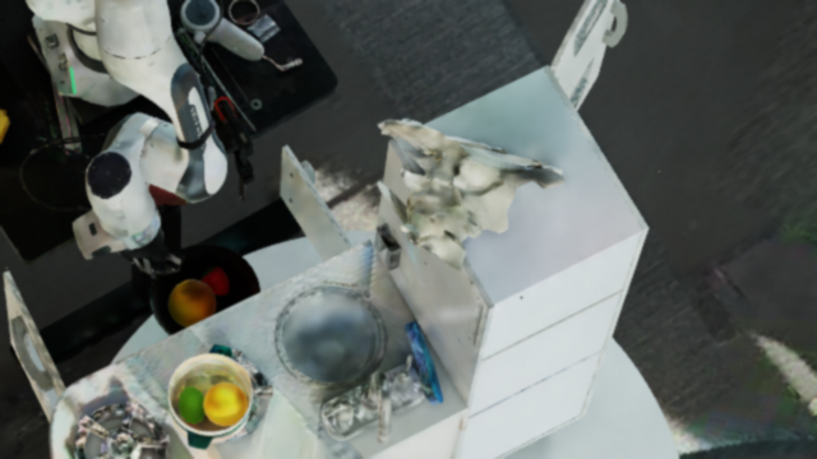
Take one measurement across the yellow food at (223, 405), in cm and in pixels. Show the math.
Physical span ≈ 6.2 cm
Opposite edges: (210, 419), (240, 388)
Span in pixels = √((240 - 210)² + (419 - 388)²) = 43 px
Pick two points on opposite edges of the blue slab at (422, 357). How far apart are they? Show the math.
Physical span ≈ 12.5 cm
Opposite edges: (411, 321), (436, 404)
Span in pixels = √((436 - 411)² + (404 - 321)²) = 87 px
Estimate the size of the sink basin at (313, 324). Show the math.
Physical span ≈ 16.6 cm
Opposite edges: (274, 337), (387, 337)
Span in pixels = 387 - 274 = 113 px
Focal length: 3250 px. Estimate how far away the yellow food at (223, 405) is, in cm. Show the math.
Depth = focal length · physical span / span in pixels = 3250 · 6.2 / 43 = 468.6 cm
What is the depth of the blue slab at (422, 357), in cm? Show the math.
Depth = focal length · physical span / span in pixels = 3250 · 12.5 / 87 = 467.0 cm
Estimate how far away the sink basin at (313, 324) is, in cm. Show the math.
Depth = focal length · physical span / span in pixels = 3250 · 16.6 / 113 = 477.4 cm
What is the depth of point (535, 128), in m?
4.52
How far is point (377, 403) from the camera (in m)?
4.72
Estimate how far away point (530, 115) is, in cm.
453.0
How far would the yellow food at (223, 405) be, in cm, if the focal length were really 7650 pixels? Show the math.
Depth = focal length · physical span / span in pixels = 7650 · 6.2 / 43 = 1103.0 cm
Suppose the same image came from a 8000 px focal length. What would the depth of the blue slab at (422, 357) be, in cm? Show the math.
Depth = focal length · physical span / span in pixels = 8000 · 12.5 / 87 = 1149.4 cm
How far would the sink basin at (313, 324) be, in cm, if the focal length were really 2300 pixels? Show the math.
Depth = focal length · physical span / span in pixels = 2300 · 16.6 / 113 = 337.9 cm
